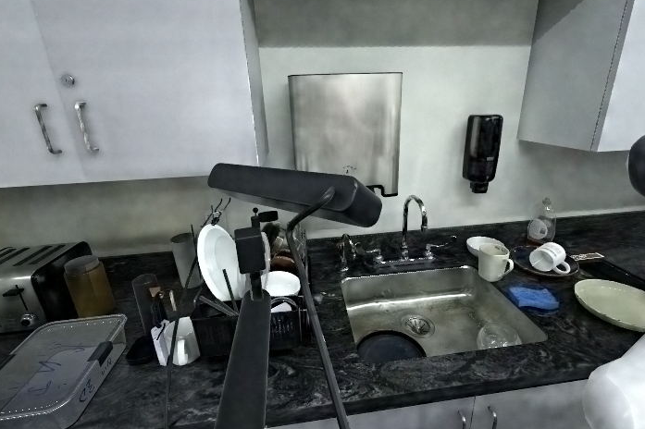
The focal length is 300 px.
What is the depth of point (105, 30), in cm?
62.1
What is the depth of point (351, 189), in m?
0.192
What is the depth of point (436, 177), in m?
1.174
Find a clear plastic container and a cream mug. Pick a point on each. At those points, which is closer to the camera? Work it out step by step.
Clear plastic container: pixel (8, 410), depth ~ 56.9 cm
Cream mug: pixel (494, 271), depth ~ 102.1 cm
Compare the depths: 56.9 < 102.1
Closer to the camera: clear plastic container
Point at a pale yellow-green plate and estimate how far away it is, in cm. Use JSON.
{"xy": [622, 307], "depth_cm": 88.7}
